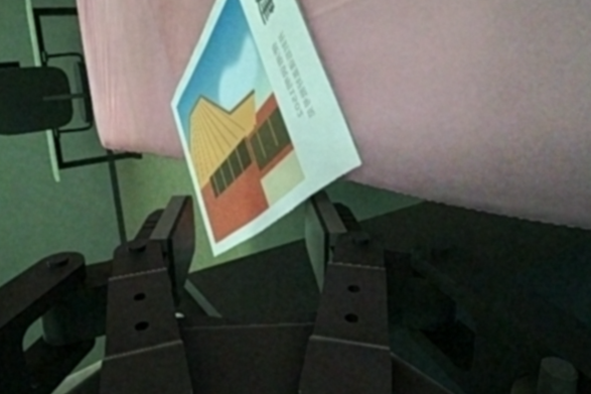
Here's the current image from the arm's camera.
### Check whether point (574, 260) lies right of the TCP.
yes

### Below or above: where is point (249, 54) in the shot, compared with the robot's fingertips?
above

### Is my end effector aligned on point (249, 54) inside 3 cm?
no

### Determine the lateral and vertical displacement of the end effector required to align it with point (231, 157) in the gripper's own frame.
left by 0.8 cm / up by 1.3 cm

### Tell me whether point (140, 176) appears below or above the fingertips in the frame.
above

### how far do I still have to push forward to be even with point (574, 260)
about 11.8 cm

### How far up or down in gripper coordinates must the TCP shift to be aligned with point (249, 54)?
up by 5.8 cm

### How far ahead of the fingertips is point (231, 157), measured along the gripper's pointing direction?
about 4.0 cm

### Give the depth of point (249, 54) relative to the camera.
about 15.9 cm

